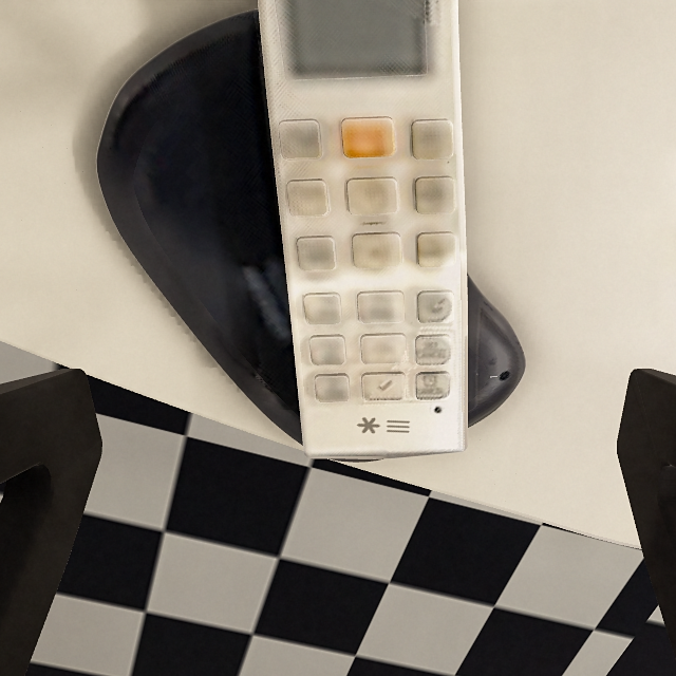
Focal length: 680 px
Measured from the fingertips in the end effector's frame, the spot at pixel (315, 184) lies 1.2 cm left, 1.4 cm up and 7.0 cm forward.
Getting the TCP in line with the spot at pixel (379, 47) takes 0.3 cm right and 4.2 cm up.
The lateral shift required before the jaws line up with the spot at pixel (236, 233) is 3.6 cm left.
